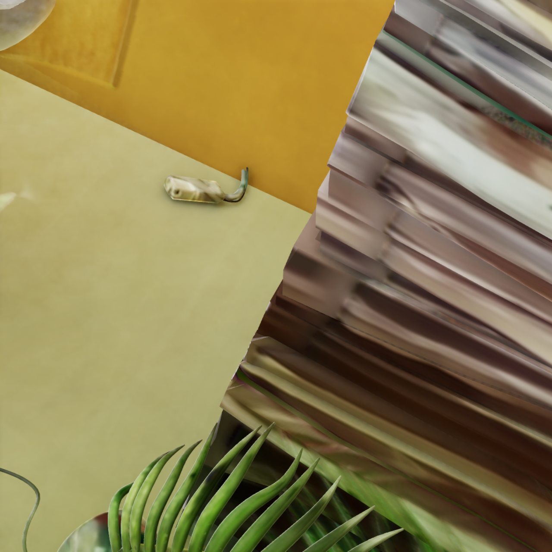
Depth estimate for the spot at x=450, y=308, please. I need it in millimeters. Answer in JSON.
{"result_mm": 697}

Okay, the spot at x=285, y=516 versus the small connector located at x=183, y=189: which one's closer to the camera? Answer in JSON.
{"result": "spot at x=285, y=516"}

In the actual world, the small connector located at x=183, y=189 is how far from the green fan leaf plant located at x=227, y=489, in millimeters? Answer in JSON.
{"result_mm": 454}

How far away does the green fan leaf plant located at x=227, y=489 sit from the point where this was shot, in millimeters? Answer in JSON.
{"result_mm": 678}

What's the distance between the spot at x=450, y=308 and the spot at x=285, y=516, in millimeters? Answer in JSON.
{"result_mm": 158}

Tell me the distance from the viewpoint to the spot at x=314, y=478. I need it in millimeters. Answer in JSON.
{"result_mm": 742}

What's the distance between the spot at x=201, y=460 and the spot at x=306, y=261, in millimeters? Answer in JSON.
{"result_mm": 114}

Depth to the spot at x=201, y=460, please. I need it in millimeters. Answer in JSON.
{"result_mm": 700}

